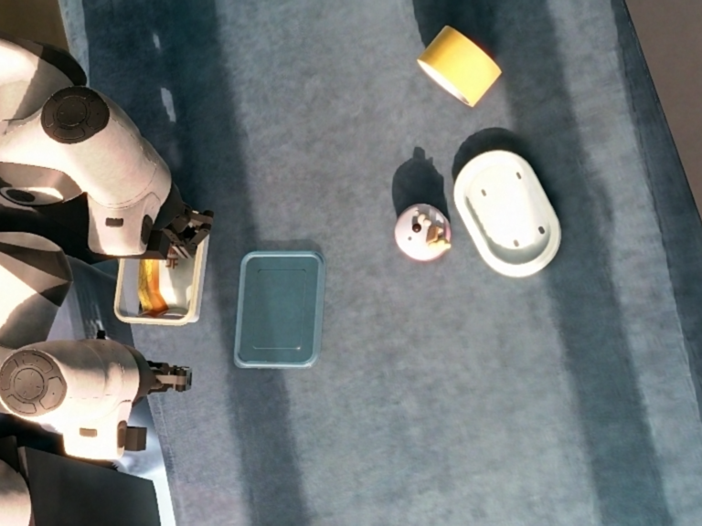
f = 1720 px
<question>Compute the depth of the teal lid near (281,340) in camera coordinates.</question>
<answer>about 7.0 feet</answer>
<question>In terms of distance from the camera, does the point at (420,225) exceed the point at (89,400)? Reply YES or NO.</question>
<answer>YES</answer>
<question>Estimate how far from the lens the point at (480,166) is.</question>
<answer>about 6.9 feet</answer>
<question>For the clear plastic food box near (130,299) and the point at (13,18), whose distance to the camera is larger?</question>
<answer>the point at (13,18)</answer>
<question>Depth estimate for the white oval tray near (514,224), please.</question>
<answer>about 6.8 feet</answer>
